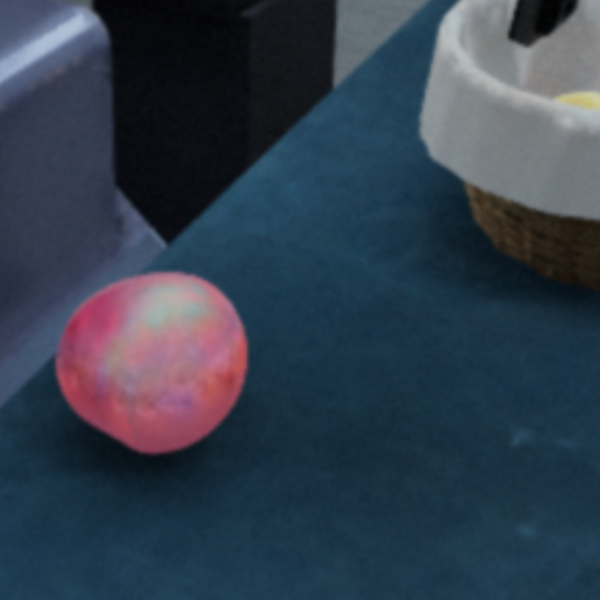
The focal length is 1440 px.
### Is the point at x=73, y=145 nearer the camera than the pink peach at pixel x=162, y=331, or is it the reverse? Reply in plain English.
Between the point at x=73, y=145 and the pink peach at pixel x=162, y=331, the lens is nearest to the pink peach at pixel x=162, y=331.

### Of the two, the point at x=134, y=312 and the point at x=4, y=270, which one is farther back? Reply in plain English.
Between the point at x=134, y=312 and the point at x=4, y=270, the greater distance from the camera belongs to the point at x=4, y=270.

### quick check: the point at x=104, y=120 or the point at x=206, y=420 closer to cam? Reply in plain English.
The point at x=104, y=120 and the point at x=206, y=420 differ in depth, and the closer of them is the point at x=206, y=420.

